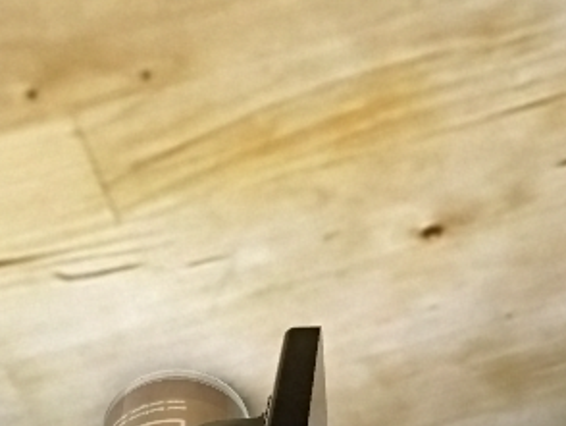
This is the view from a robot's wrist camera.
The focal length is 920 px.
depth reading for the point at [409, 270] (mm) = 274
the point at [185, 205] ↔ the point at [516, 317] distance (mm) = 109
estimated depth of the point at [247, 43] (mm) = 243
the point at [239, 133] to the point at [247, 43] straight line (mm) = 24
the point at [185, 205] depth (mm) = 260
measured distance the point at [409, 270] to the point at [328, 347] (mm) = 35
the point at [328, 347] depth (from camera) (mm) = 283
